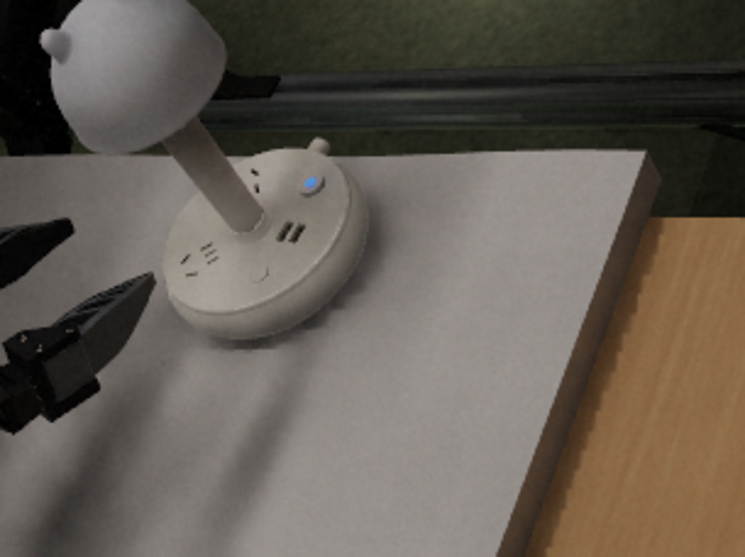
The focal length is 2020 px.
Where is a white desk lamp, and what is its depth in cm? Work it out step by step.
Location: (221, 250)
Edges: (78, 5), (317, 310)
Size in the image = √((317 − 78)² + (310 − 5)²) = 387 px
Real size ≈ 20.6 cm
Distance = focal length × real size / size in the image = 2020 × 20.6 / 387 = 107.5 cm
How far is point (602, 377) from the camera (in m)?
0.970
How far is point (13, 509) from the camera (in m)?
1.085
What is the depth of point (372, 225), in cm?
109.0
